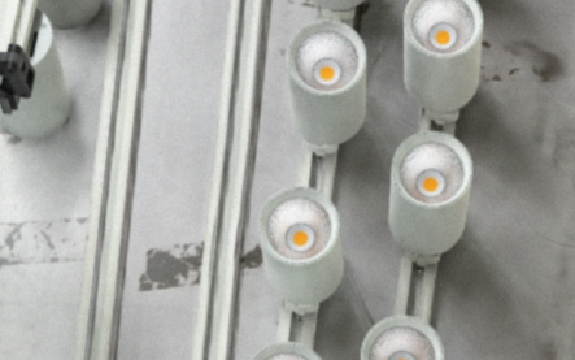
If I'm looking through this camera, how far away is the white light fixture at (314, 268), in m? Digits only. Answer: 2.59
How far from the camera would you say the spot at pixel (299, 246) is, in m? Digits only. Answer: 2.63
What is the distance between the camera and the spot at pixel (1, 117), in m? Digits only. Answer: 2.83
